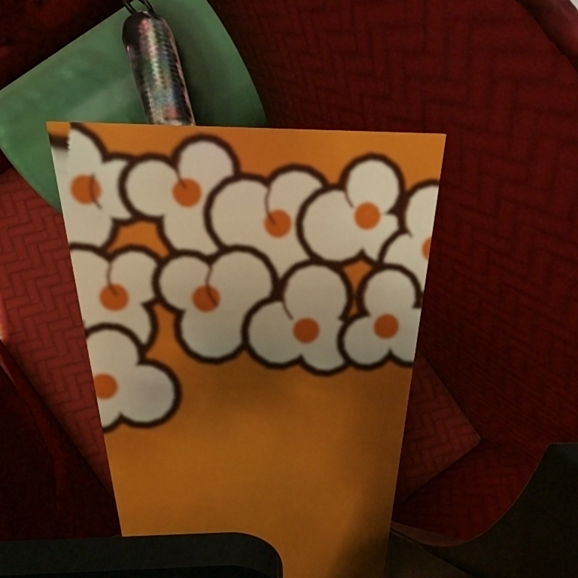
### The orange floral container at (236,299) nearer to the lens than the shiny metallic cylinder at (172,105)? Return a boolean.
True

### Which sits in front relative to the camera, the point at (130,312) or the point at (458,296)?
The point at (130,312).

### Compute the depth of the point at (145,406) in camera coordinates.
0.087 meters.

